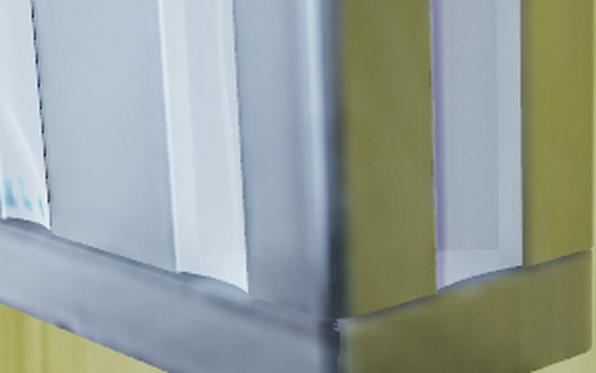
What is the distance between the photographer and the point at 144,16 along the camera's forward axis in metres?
0.11

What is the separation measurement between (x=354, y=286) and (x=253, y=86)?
1.6 cm

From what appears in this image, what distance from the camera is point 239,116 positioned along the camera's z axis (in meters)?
0.10

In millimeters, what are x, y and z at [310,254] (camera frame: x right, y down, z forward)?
(1, 5, 99)

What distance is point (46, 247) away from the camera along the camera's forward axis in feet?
0.43

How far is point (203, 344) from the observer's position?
11.2cm

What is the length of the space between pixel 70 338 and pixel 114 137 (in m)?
0.27

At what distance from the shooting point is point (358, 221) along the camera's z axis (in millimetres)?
99

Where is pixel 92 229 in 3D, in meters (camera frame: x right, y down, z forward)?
(-0.018, 0.004, 0.123)

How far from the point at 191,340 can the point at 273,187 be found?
0.02 m

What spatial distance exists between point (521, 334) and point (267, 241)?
23mm

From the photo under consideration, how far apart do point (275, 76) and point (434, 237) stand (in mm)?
17

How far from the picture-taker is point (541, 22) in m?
0.11

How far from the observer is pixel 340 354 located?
10.0 cm

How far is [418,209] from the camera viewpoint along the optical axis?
0.10m

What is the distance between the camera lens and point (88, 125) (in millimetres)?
121

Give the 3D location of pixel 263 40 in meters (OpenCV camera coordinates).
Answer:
(-0.002, -0.010, 0.100)
